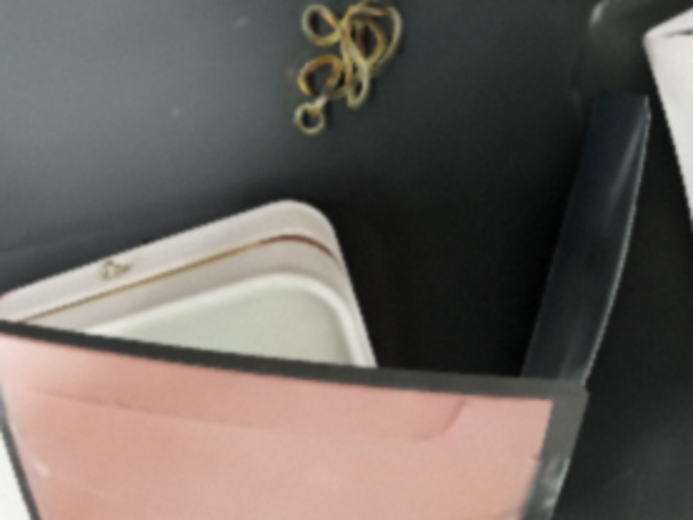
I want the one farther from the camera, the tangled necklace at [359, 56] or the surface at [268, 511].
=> tangled necklace at [359, 56]
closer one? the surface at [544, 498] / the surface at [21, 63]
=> surface at [544, 498]
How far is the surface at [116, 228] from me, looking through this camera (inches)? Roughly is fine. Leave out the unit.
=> 5
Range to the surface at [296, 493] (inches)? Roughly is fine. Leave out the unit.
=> 3
